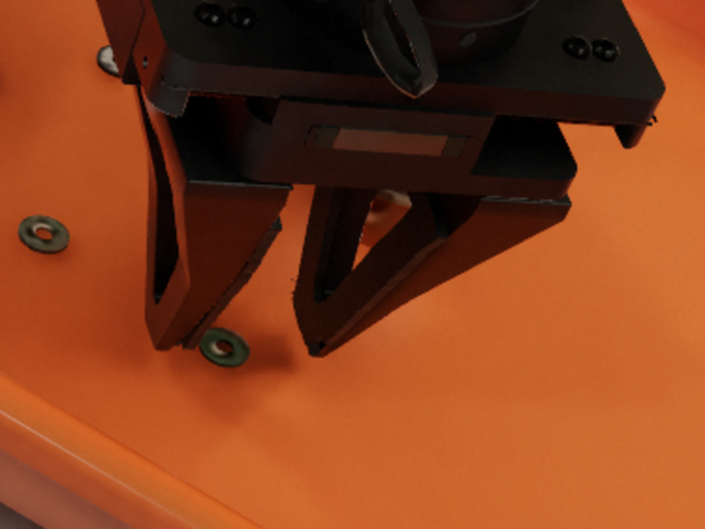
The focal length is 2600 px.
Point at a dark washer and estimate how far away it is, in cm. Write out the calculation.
Position in the image: (62, 241)
Edges: (20, 223), (66, 246)
Size in pixels = sqrt((66 - 20)**2 + (246 - 223)**2) = 51 px
Real size ~ 1.1 cm
Distance = focal length * real size / size in pixels = 2600 * 1.1 / 51 = 56.1 cm
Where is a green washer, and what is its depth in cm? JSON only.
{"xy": [222, 358], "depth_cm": 56.3}
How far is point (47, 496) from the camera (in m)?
0.50
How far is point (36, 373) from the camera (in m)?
0.54
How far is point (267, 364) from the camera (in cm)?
56.9
